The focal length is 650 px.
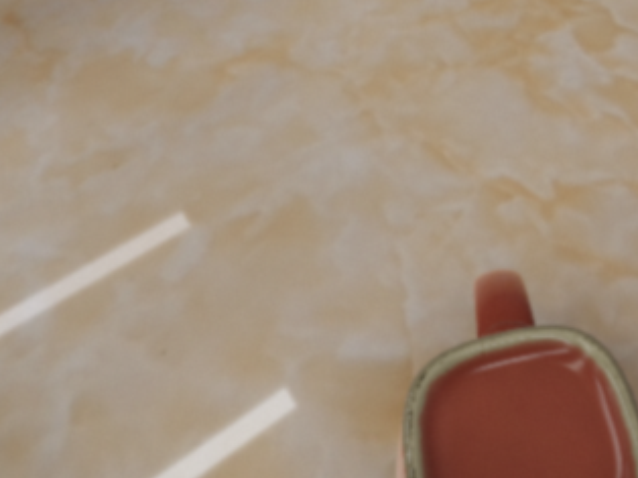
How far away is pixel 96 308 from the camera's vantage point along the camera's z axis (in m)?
0.277

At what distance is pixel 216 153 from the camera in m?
0.306

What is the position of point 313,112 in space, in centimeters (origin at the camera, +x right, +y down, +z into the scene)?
(0.0, -5.8, 30.5)

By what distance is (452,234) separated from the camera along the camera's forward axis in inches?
9.74

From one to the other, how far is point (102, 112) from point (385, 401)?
0.205 meters

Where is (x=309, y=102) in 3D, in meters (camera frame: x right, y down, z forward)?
(-0.001, -0.064, 0.309)

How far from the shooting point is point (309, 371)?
0.235m

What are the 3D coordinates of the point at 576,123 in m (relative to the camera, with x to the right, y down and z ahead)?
(0.110, -0.050, 0.259)

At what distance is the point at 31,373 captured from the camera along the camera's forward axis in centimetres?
26.8

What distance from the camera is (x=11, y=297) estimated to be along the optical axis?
0.955 ft

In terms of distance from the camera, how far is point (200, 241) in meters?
0.281

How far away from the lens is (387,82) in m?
0.303

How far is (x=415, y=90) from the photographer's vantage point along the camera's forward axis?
29.6 cm
